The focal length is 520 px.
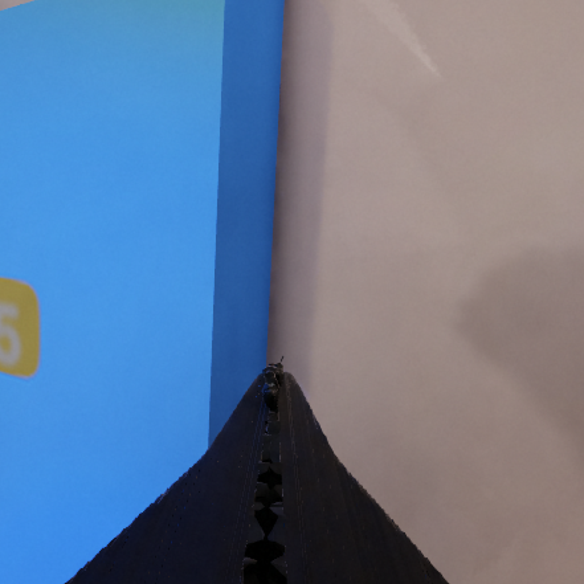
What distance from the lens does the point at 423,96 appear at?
0.428 feet

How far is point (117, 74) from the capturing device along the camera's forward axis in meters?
0.143

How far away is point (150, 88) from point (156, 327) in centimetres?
6.5

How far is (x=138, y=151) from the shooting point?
0.142 m

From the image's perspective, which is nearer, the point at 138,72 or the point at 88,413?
the point at 138,72

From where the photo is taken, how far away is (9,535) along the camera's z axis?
195 mm

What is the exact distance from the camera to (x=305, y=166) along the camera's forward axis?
14.9cm

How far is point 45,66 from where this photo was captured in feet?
0.518

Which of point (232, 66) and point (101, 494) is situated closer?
point (232, 66)

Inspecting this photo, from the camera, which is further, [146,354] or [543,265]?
[146,354]

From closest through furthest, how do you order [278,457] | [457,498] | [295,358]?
1. [278,457]
2. [457,498]
3. [295,358]

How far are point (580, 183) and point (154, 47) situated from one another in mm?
110

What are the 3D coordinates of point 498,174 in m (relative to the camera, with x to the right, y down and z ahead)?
(0.049, -0.028, 0.124)

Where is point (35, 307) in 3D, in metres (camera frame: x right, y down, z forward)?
(-0.086, 0.005, 0.173)

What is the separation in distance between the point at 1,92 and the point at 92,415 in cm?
11.1

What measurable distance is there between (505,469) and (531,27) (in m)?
0.105

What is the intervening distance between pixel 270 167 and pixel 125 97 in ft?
0.147

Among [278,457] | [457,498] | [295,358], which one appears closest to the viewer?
[278,457]

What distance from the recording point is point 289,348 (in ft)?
0.520

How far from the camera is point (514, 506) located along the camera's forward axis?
130mm

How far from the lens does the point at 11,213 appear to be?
0.572 feet

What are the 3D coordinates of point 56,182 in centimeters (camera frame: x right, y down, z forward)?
(-7.4, -3.4, 16.1)

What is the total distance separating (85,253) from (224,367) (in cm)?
5.7
